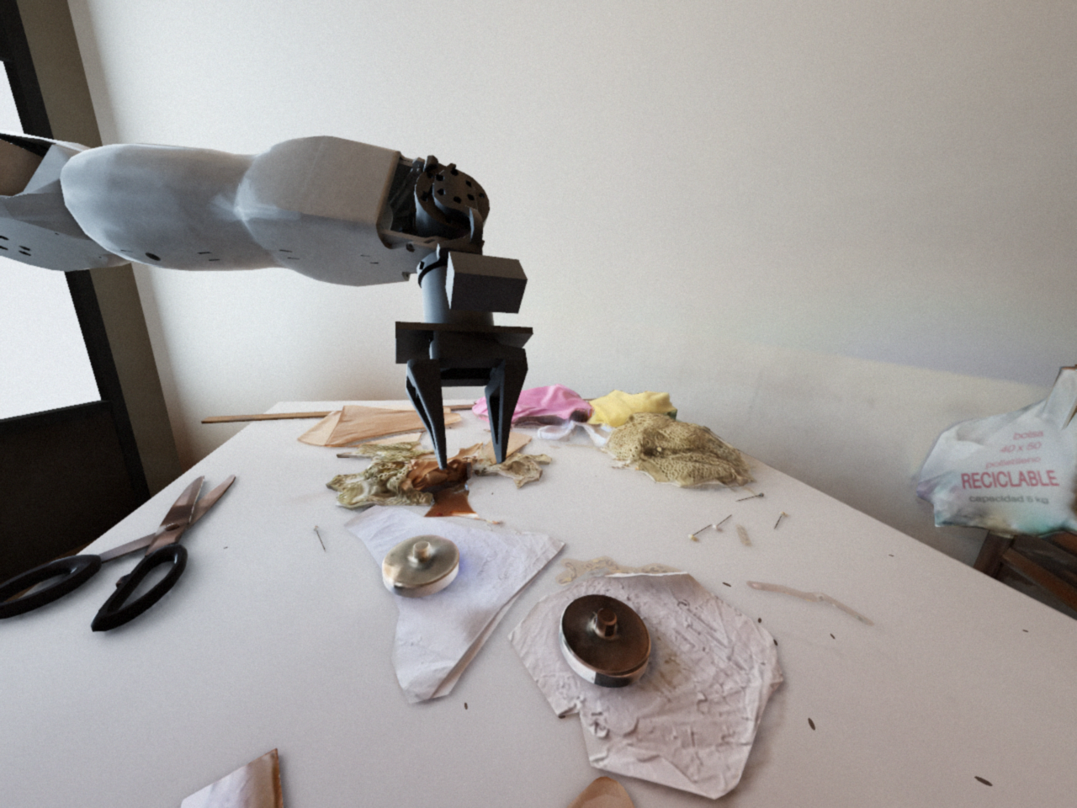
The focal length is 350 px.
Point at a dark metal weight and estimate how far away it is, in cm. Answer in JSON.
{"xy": [591, 633], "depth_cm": 26.8}
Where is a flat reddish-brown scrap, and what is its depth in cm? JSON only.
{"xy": [452, 499], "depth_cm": 45.5}
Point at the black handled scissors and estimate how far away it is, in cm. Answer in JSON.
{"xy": [167, 542], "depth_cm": 33.7}
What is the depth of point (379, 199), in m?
0.284
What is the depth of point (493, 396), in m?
0.306
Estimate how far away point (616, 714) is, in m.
0.228
